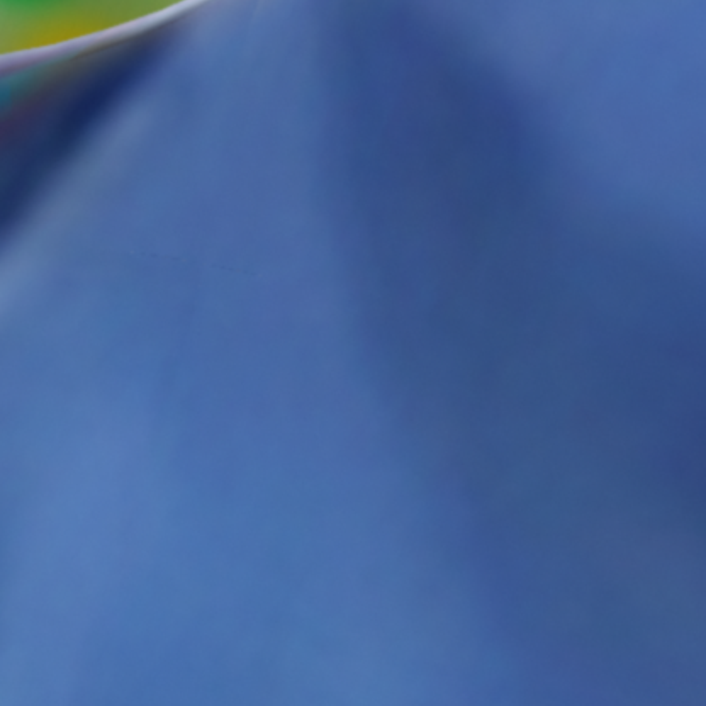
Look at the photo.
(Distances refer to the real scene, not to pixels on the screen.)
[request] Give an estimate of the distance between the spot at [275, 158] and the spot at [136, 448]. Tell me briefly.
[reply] I'd say 0.020m.
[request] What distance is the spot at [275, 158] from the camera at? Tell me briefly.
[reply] The depth is 0.082m.
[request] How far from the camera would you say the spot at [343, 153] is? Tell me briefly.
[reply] The spot at [343, 153] sits about 0.078m away.
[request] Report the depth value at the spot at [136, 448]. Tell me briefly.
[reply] It's roughly 0.080m from the lens.
